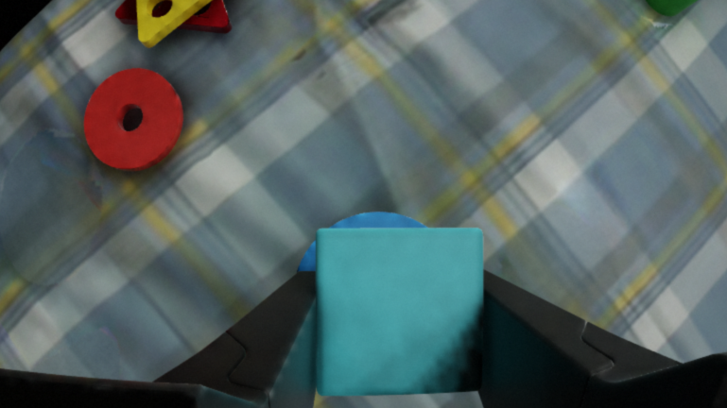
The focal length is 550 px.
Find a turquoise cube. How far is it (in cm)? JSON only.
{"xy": [395, 288], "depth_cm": 9.5}
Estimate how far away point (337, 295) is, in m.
0.094
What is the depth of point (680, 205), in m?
0.231
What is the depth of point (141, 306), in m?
0.217
